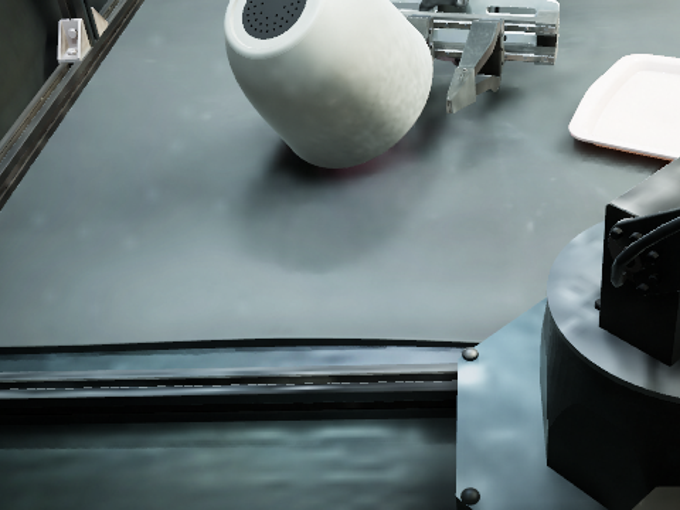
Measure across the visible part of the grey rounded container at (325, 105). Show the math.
Real size ~ 13.1 cm
Opposite edges: (238, 84), (430, 84)
Size in pixels = 430 - 238 = 192 px
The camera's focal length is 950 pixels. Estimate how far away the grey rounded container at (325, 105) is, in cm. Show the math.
Depth = focal length * real size / size in pixels = 950 * 13.1 / 192 = 64.8 cm
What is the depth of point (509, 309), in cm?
53.4
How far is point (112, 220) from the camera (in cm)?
63.8
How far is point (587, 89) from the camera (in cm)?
74.0
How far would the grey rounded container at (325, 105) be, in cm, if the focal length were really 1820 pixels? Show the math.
Depth = focal length * real size / size in pixels = 1820 * 13.1 / 192 = 124.2 cm
